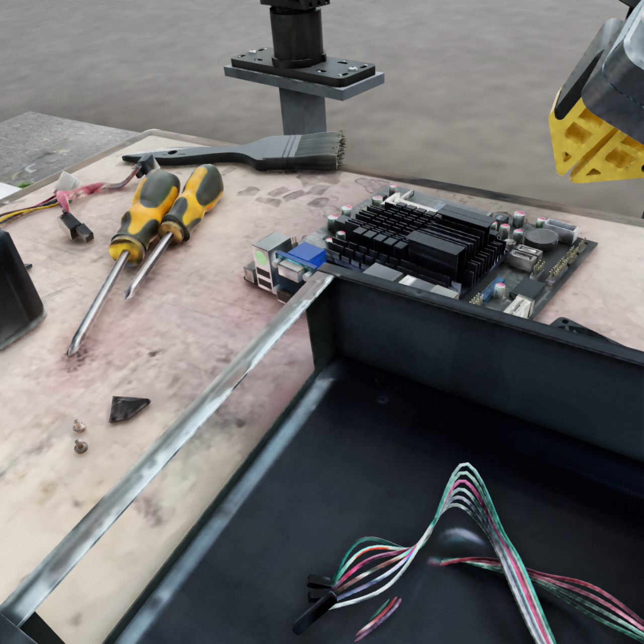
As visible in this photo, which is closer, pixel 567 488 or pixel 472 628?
pixel 472 628

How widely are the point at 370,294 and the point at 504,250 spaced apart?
139mm

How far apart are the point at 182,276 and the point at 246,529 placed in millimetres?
205

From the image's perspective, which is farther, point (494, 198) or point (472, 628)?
point (494, 198)

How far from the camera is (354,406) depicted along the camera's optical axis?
271 mm

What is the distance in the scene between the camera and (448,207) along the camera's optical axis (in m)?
0.36

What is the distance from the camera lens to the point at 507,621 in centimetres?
19.1

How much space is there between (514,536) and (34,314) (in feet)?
0.97

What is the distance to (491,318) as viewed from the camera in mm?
227

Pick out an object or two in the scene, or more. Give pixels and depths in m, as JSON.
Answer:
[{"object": "black handled cleaning brush", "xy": [295, 153], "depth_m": 0.506}, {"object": "red cable", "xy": [67, 225], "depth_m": 0.420}, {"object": "long yellow handled screwdriver", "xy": [160, 199], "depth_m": 0.424}]

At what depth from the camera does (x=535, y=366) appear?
237 millimetres

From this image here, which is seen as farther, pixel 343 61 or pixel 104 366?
pixel 343 61

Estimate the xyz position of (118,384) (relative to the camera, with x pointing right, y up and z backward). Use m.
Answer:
(-0.111, -0.034, -0.302)

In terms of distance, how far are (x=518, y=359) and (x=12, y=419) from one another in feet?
0.82

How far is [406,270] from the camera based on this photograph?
0.34 m

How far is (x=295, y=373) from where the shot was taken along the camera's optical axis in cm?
30.0

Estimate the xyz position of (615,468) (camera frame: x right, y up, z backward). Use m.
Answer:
(0.125, -0.062, -0.237)

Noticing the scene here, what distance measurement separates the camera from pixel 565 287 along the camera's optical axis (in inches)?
13.58
